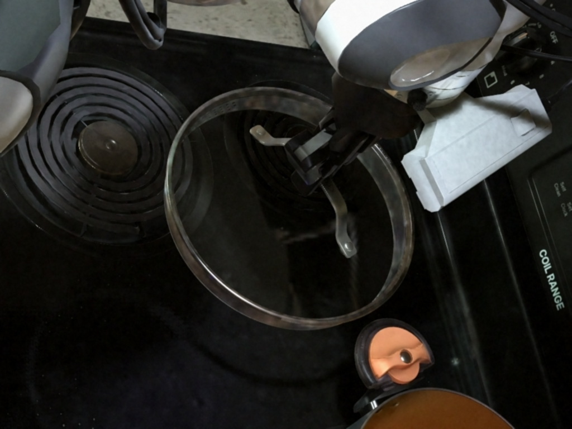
Input: Estimate the distance between the camera and the spot at pixel (453, 144). Report lengths in centimeters. Roughly is fine. Digits only.
Output: 82
Input: Estimate the distance between the camera and the spot at pixel (179, 258). Report lengths in centimeters. Roughly is fine. Digits only.
Output: 120
Input: Estimate the distance between the camera and the spot at pixel (509, 318). Report lengths in centimeters. Roughly is fine. Digits only.
Output: 127
Input: Estimate the distance between the camera and the spot at pixel (165, 116). Report lengths in centimeters. Roughly is fine. Digits only.
Output: 126
Input: Estimate the distance between the camera and the spot at pixel (469, 229). Report lengths in centimeters. Roughly is fine. Digits only.
Output: 134
Input: Estimate the distance between the camera and the spot at pixel (422, 189). Report lengths in centimeters. Roughly is fine. Digits only.
Output: 81
Input: Estimate how far from the lens the spot at pixel (382, 21) is. Report lengths in centimeters. Roughly is fine. Digits only.
Output: 68
